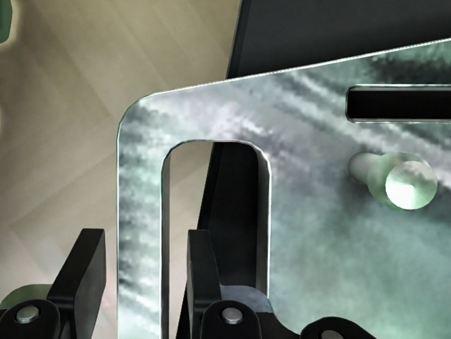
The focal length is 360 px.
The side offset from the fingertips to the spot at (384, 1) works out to 7.7 centimeters to the right.
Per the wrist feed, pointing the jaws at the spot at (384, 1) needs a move up.
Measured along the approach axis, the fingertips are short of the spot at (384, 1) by 1.1 centimeters.
